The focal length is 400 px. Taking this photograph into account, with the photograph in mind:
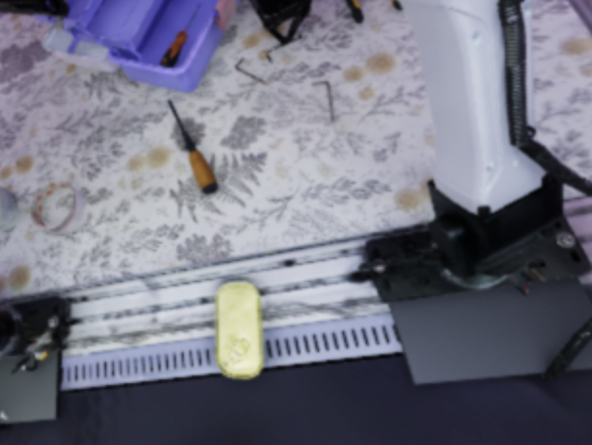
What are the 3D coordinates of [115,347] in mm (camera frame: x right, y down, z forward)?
(-249, 166, 512)

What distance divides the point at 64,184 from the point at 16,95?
0.865 ft

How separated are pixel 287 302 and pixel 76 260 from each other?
0.317 m

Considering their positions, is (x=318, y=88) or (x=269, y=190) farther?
(x=318, y=88)

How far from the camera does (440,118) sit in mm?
340

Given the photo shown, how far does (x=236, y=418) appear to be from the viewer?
0.489 m

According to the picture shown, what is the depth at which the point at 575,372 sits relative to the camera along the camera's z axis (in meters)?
0.501

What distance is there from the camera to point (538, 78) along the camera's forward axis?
1.942 ft

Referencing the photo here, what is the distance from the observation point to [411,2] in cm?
26.5

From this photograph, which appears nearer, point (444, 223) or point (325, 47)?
point (444, 223)

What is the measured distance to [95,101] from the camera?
0.623 m

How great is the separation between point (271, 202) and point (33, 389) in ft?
1.349

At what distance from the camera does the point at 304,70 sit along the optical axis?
61.5cm

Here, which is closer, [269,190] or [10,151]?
[269,190]

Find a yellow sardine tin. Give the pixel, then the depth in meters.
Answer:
(229, 302), 0.501 meters

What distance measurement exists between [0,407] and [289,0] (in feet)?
2.185

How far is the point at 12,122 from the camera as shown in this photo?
0.620m

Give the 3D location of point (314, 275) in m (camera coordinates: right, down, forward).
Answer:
(0.010, 0.060, 0.532)
